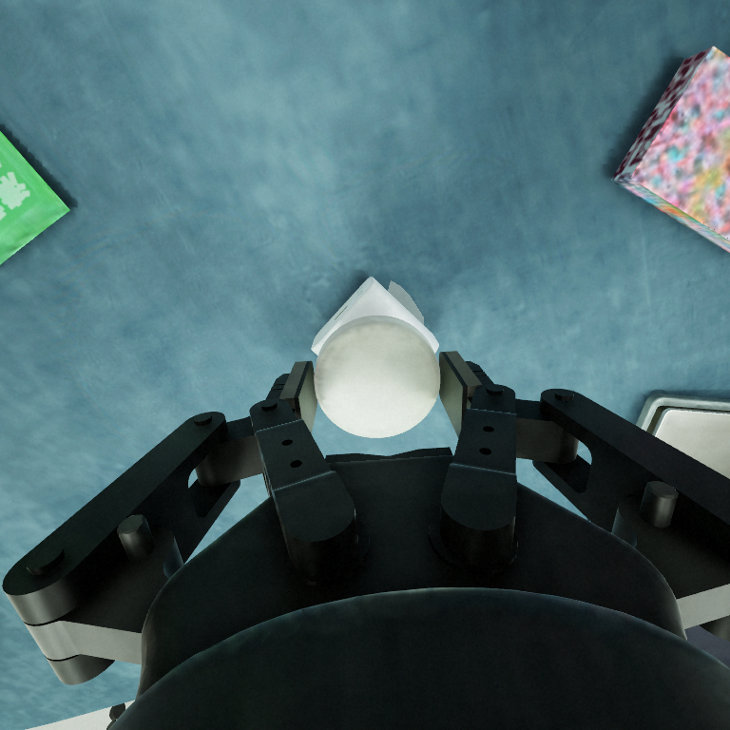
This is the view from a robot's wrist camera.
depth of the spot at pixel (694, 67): 0.166 meters
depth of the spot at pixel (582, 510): 0.097 meters
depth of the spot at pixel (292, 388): 0.127 meters
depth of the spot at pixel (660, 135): 0.173 meters
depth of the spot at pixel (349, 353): 0.148 meters
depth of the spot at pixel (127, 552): 0.072 meters
